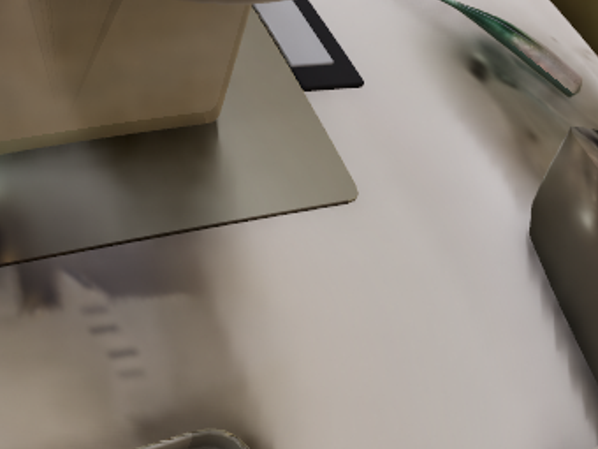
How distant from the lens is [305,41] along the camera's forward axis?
11.53 inches

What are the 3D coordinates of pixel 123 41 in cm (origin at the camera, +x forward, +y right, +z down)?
(19.1, -5.3, -5.8)

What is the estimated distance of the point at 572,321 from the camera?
245mm

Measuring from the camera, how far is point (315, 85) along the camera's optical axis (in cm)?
27.9

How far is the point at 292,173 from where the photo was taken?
0.24 m

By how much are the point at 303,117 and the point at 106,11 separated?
0.10 meters

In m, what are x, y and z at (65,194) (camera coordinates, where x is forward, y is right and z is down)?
(0.209, -0.079, -0.011)

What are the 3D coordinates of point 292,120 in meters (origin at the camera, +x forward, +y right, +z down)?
(0.262, -0.002, -0.042)

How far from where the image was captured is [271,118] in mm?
259

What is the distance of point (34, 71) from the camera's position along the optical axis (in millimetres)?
183

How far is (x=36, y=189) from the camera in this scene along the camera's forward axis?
0.21 m

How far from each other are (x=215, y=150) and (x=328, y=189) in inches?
1.77

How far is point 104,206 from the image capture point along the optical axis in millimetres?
211

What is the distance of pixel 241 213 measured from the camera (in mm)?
227
